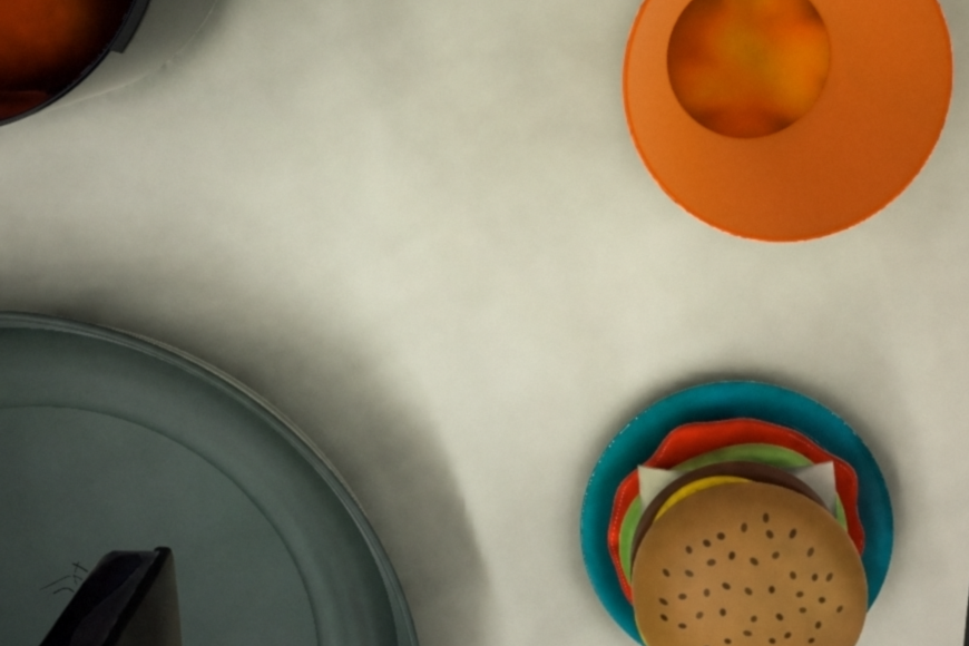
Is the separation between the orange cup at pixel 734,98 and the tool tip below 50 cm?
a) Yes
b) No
a)

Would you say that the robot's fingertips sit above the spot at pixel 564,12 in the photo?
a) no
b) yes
a)

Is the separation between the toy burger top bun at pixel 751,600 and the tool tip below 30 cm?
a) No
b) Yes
b)

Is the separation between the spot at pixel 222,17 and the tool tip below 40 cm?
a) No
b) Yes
b)

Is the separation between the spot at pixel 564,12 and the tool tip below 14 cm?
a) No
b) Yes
a)

